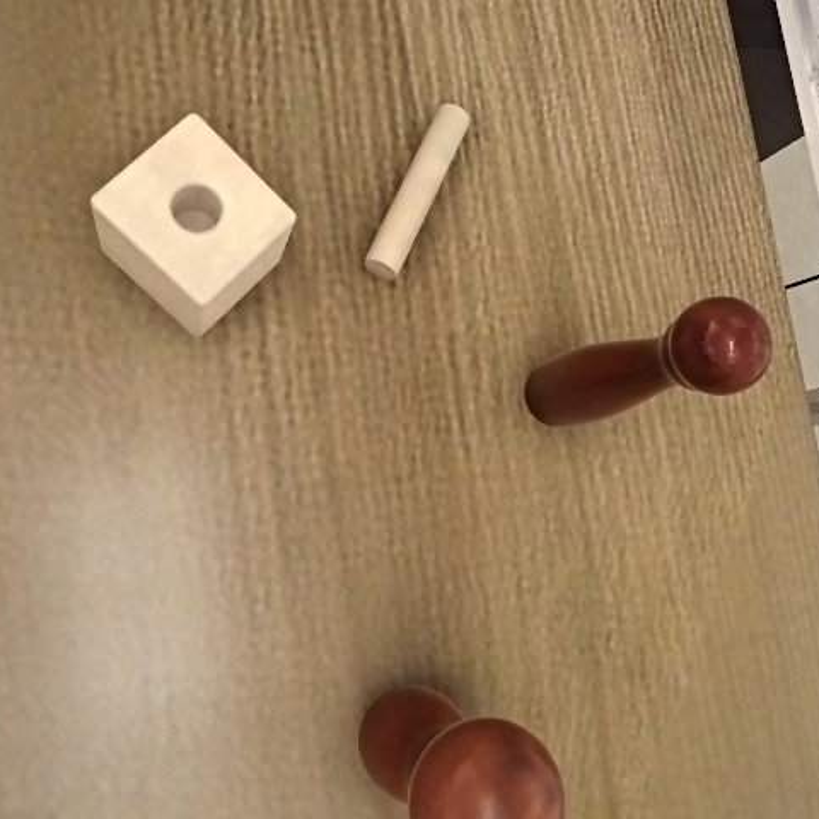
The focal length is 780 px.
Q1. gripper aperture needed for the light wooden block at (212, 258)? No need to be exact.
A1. I'd say 4 cm.

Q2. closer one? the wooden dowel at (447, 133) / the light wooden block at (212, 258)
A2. Looks like the light wooden block.

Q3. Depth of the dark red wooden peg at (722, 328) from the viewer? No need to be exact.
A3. 14 cm or so.

